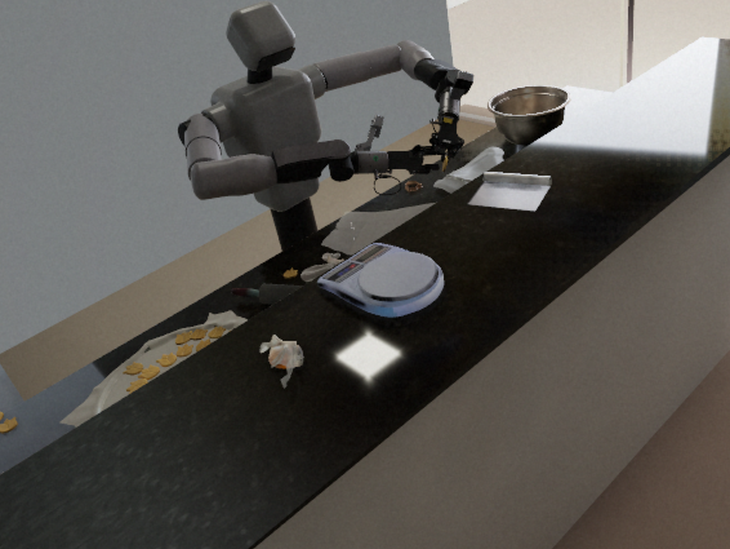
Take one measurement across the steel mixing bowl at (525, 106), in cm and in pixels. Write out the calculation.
True span ≈ 24.8 cm
Edges: (496, 127), (568, 91)
Span in pixels = √((568 − 496)² + (127 − 91)²) = 80 px
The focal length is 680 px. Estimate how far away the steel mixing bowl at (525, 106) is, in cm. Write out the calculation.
Distance from the camera = focal length × true span ÷ span in pixels = 680 × 24.8 ÷ 80 = 210.8 cm
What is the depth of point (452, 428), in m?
1.39
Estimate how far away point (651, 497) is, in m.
2.00
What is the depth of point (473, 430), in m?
1.45
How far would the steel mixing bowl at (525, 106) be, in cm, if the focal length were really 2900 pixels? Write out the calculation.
Distance from the camera = focal length × true span ÷ span in pixels = 2900 × 24.8 ÷ 80 = 899.0 cm
